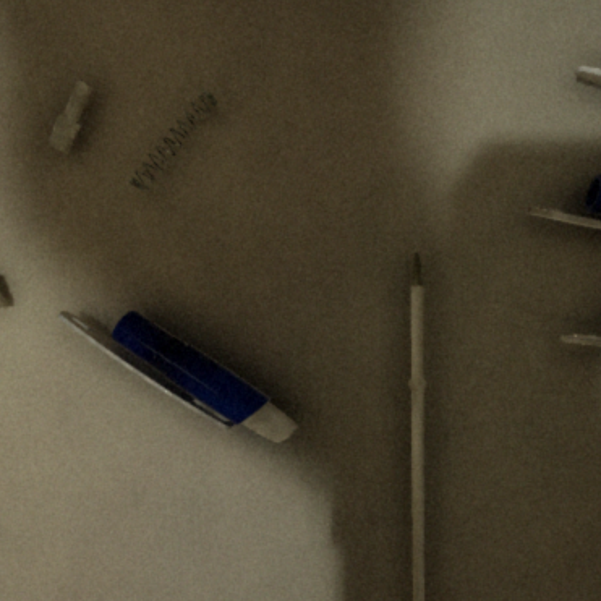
Does point x=34, y=394 sit beyond the 10 inches mark from the camera? Write 1 for yes and 0 for no. 0
What's the camera's distance to point x=209, y=255? (Unit: inches) Estimated at 5.7 inches.
depth from camera for point x=477, y=313
(Unit: inches) Roughly 5.3 inches.
How far does the camera sit from point x=409, y=253? (Unit: inches) I'd estimate 5.4 inches.
